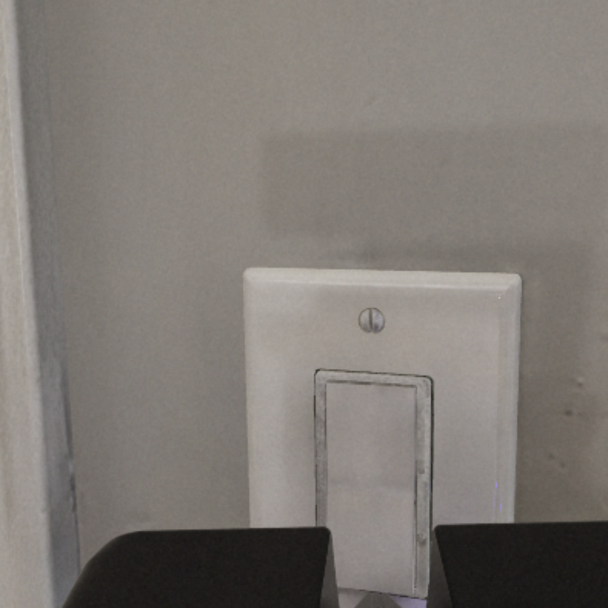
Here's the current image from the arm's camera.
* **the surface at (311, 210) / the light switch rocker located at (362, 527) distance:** 9 cm
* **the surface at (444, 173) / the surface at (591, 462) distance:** 9 cm
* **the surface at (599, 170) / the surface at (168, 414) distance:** 15 cm
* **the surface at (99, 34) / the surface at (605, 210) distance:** 16 cm
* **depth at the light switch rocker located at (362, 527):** 16 cm
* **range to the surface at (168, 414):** 19 cm
